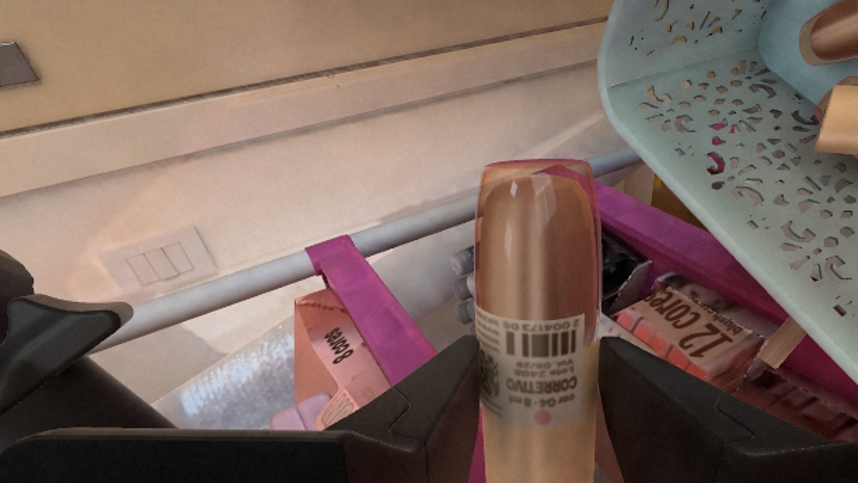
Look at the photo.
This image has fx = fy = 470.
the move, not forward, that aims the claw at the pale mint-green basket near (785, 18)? 14.4 centimetres to the right, then 10.0 centimetres up
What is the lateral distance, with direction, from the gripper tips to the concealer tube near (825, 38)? 14.1 centimetres to the right
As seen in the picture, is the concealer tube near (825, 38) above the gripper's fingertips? yes
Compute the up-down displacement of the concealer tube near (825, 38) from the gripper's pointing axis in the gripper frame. 8.5 centimetres up
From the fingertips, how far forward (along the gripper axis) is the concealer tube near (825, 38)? ~15.1 centimetres
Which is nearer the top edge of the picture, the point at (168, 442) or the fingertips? the fingertips
